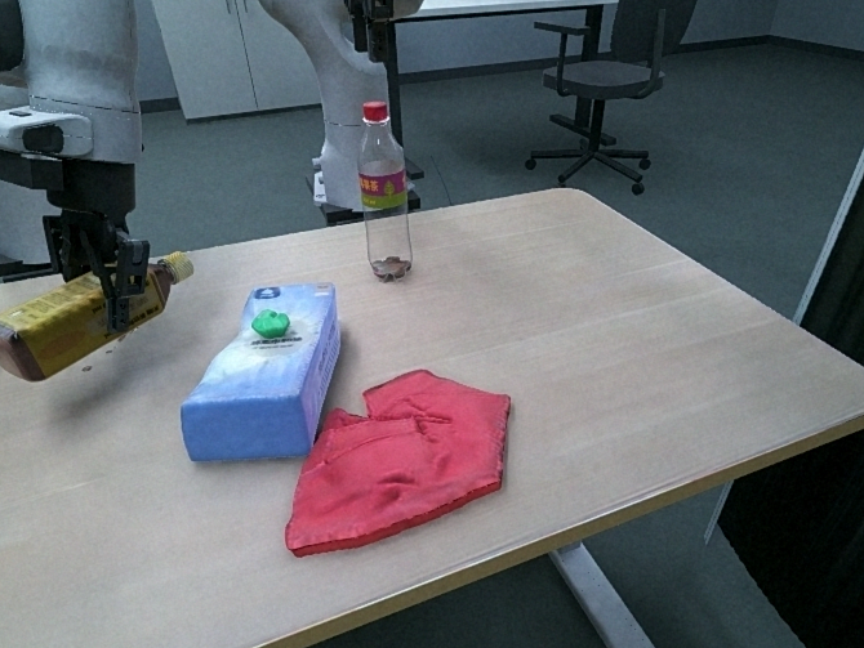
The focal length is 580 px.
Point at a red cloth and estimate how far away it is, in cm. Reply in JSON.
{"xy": [374, 470], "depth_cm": 51.6}
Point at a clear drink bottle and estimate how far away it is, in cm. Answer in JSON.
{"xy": [381, 147], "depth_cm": 73.0}
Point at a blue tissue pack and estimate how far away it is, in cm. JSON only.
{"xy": [274, 407], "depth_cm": 52.6}
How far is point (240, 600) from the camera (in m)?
0.450
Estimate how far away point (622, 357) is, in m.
0.696
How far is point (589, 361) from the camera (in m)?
0.690
